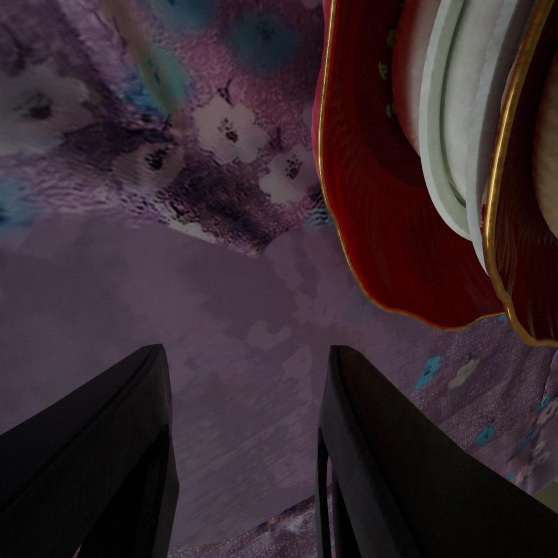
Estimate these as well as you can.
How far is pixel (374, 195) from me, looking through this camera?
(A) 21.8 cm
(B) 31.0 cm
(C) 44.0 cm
(A) 21.8 cm
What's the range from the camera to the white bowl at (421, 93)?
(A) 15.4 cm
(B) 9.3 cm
(A) 15.4 cm
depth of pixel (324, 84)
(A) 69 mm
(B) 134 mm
(B) 134 mm
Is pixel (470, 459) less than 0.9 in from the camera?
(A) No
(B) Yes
(A) No
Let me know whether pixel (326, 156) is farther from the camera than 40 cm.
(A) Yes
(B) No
(B) No
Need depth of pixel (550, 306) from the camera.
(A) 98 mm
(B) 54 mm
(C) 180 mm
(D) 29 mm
(C) 180 mm
